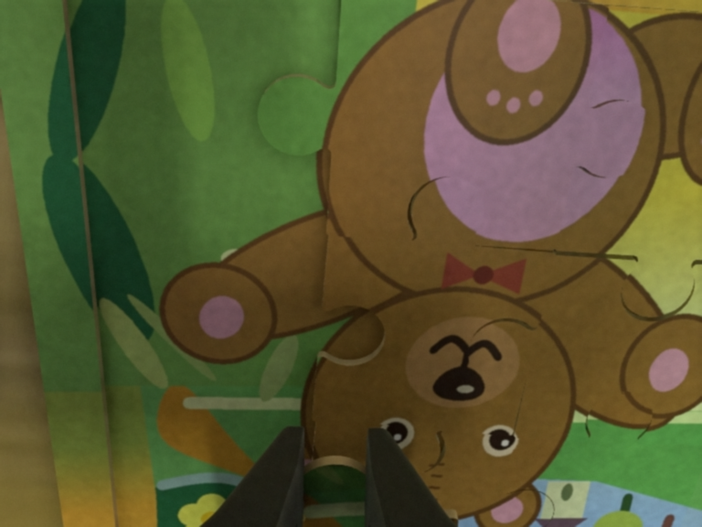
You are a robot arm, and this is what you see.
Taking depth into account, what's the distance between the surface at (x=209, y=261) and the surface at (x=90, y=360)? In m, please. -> Looks like 0.031 m.
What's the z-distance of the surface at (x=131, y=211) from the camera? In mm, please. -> The camera is 126 mm from the surface at (x=131, y=211).
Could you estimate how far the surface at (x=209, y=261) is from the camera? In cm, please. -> Its depth is about 13.0 cm.
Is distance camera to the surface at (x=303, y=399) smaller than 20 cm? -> Yes
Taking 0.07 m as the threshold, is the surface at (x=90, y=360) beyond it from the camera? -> Yes
